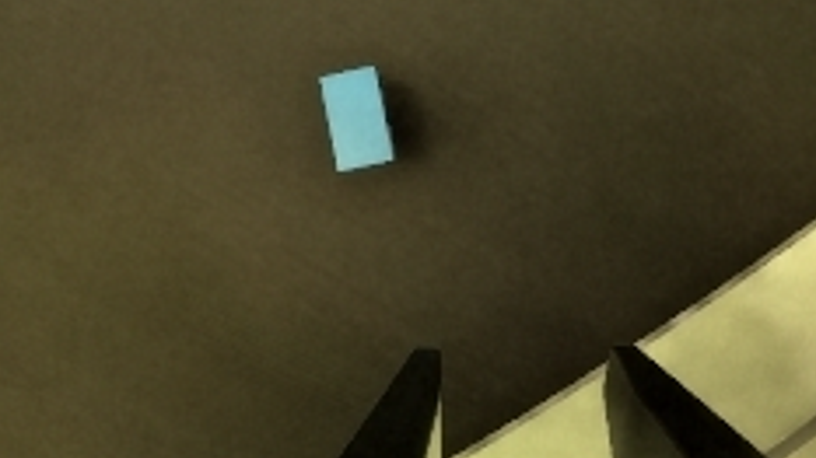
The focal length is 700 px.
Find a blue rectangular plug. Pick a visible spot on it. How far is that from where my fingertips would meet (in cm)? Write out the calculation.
Where the fingertips would meet: pixel (523, 372), depth ~ 11.2 cm
Blue rectangular plug: pixel (362, 141), depth ~ 14.6 cm
Forward = object depth - fingertip depth = 14.6 - 11.2 = 3.4 cm
Right of the fingertips ~ -3.0 cm
Down from the fingertips ~ -4.5 cm
Distance = sqrt(forward**2 + right**2 + down**2) = sqrt(3.4**2 + (-3.0)**2 + (-4.5)**2) = 6.4 cm
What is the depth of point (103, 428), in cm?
18.4
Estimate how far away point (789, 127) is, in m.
0.172
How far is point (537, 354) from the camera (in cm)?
18.1
